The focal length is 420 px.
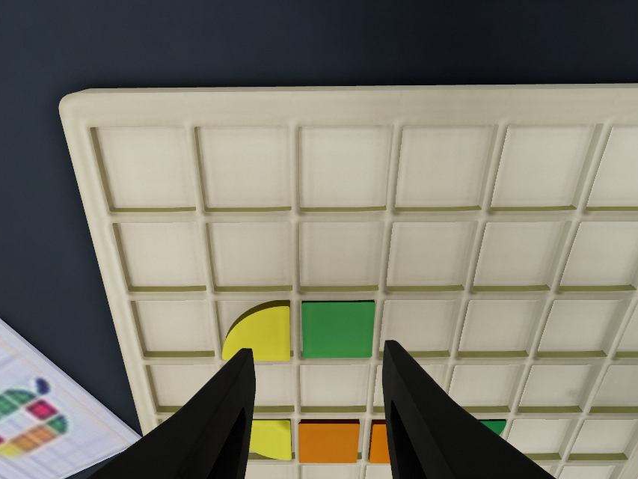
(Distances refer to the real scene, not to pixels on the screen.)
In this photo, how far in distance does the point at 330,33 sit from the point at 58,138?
0.086 m

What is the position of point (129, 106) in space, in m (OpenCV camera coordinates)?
(-0.050, -0.035, 0.110)

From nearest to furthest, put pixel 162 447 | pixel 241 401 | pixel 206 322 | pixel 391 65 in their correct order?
pixel 162 447 → pixel 241 401 → pixel 391 65 → pixel 206 322

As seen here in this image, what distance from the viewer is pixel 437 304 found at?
0.145 meters

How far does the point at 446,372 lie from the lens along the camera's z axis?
0.155m

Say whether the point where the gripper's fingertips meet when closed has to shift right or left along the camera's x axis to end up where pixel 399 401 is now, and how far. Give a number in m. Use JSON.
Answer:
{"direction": "right", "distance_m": 0.017}

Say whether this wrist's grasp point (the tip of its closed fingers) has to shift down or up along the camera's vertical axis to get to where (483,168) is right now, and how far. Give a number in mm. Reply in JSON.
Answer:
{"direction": "up", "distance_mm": 54}

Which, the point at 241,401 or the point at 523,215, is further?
the point at 523,215

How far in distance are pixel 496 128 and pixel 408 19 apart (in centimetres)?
3.8

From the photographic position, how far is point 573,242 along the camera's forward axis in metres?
0.130

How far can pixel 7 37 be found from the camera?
0.111m

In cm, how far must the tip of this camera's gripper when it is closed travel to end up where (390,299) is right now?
3.9

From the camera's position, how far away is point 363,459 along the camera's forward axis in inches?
7.00

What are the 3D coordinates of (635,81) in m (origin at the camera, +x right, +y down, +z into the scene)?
(0.089, -0.045, 0.119)

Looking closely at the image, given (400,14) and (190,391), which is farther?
(190,391)

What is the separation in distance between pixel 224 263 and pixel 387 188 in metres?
0.058

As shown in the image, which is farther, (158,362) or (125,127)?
(158,362)

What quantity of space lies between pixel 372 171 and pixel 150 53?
0.070 m

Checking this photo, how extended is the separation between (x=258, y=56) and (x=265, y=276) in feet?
0.221

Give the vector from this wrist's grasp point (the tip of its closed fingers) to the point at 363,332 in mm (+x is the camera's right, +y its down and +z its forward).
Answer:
(16, -1, 32)

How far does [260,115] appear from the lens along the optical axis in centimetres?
11.1

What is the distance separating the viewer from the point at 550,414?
0.166 m

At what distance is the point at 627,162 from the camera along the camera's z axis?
0.122 m

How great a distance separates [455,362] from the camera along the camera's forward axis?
0.502 feet

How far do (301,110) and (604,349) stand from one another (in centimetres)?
13.9

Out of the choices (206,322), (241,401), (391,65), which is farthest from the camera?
(206,322)

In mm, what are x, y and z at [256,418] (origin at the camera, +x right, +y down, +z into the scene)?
(-25, 71, 166)
